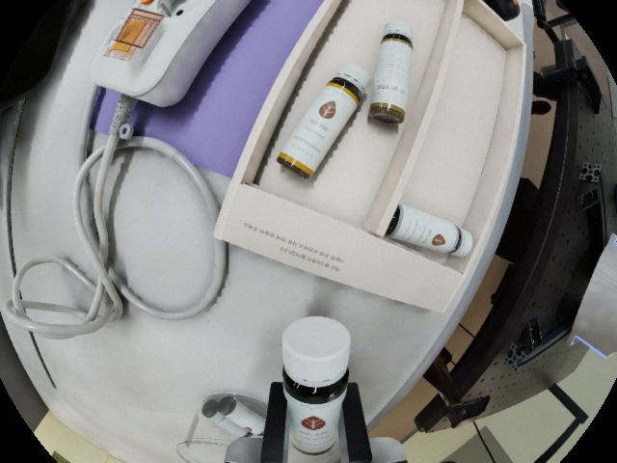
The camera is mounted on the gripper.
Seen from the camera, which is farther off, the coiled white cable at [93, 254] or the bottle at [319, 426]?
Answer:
The more distant is the coiled white cable.
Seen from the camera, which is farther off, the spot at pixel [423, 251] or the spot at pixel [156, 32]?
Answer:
The more distant is the spot at pixel [423, 251].
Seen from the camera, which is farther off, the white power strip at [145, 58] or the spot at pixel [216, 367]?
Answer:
The more distant is the spot at pixel [216, 367].
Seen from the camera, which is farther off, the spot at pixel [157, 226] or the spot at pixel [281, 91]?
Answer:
The more distant is the spot at pixel [157, 226].
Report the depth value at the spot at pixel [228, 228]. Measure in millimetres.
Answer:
About 130 mm.
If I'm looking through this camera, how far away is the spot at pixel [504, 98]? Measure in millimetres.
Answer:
The camera is 140 mm from the spot at pixel [504, 98].
